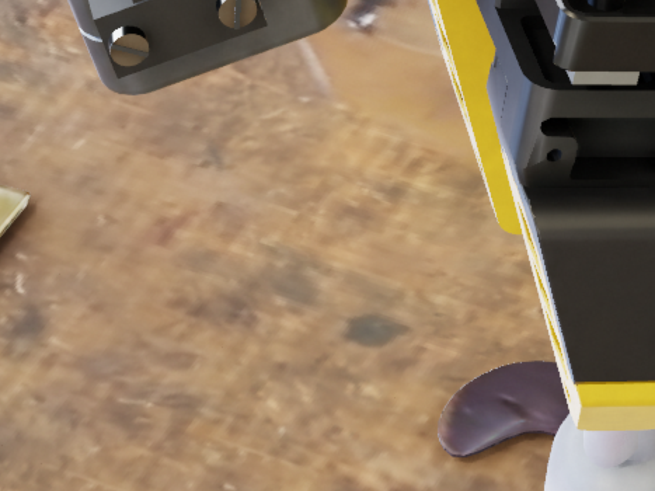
how far away is pixel (166, 9) from the camera in this shot
A rough figure will do. 63cm
Is pixel (169, 62) more in the foreground than pixel (408, 490)? (yes/no) Yes
Is pixel (89, 251) nearer than 200cm to the camera or not? (yes/no) Yes
depth from camera for pixel (260, 281)
A rough figure will do. 85cm
From where this photo was taken, how far away is pixel (330, 247)? A rough figure will do. 85cm
How far does pixel (269, 340) lie from the point of view of this shot? A rough figure will do. 83cm
How far is pixel (166, 9) to pixel (89, 251)? A rough figure will do. 23cm
